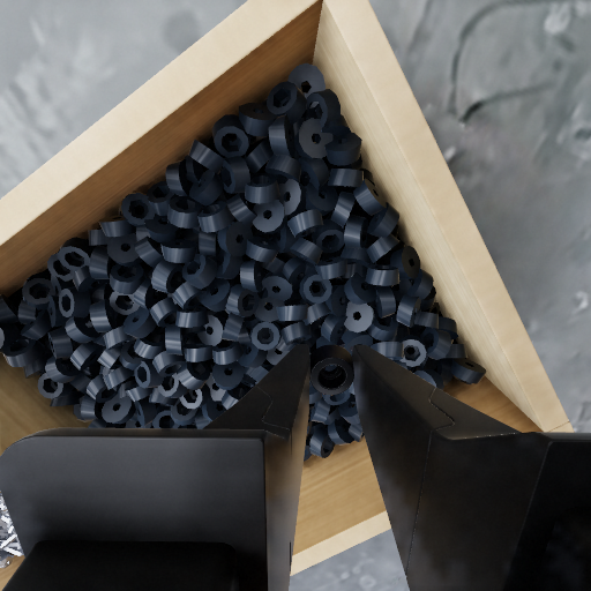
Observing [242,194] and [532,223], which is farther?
[532,223]

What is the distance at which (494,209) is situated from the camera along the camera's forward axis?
193 millimetres

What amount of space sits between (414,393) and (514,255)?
174 mm

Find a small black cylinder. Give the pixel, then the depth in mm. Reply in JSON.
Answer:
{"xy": [343, 361], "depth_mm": 103}

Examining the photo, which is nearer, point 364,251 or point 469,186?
point 364,251

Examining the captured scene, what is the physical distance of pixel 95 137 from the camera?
10.1 cm

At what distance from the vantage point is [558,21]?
167 mm

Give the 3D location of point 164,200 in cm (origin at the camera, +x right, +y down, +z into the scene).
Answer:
(-5.7, -4.1, 14.5)

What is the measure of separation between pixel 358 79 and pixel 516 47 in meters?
0.129

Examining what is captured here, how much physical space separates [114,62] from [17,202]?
108 mm

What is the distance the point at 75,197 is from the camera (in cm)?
11.3

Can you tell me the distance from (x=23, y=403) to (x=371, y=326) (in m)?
0.179

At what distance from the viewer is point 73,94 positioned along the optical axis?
17.3 centimetres

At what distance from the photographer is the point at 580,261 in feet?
0.666

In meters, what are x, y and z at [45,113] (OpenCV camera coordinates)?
(-0.131, -0.095, 0.176)

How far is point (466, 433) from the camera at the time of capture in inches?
2.21

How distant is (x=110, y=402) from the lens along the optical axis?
17.6 centimetres

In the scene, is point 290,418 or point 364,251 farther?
point 364,251
